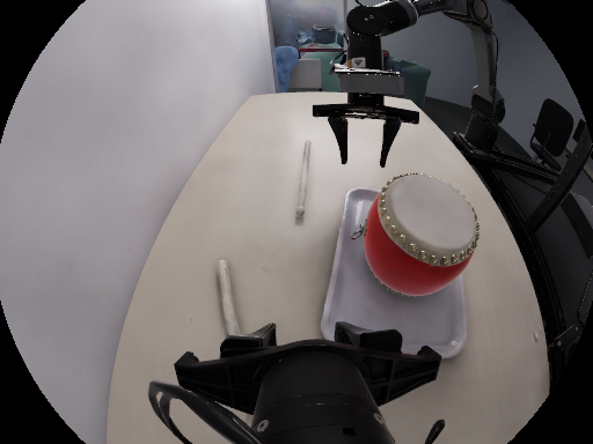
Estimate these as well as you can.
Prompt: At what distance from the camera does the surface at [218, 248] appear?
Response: 12.0 in

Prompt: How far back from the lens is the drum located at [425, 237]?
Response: 6.5 in

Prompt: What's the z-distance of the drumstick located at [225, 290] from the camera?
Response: 9.7 in

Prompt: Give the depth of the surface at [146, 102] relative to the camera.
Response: 10.1 in

